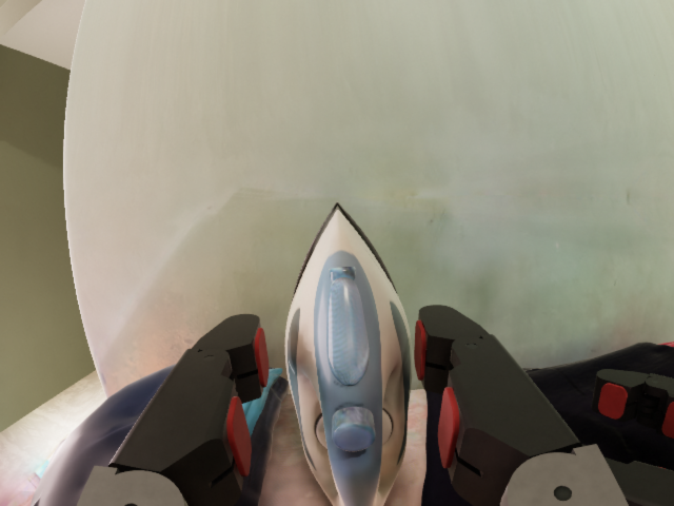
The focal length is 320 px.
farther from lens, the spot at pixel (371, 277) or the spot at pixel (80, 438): The spot at pixel (80, 438).
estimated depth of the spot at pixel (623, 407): 18.2 centimeters.
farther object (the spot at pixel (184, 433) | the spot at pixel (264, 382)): The spot at pixel (264, 382).
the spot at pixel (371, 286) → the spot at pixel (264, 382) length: 8.6 centimeters.
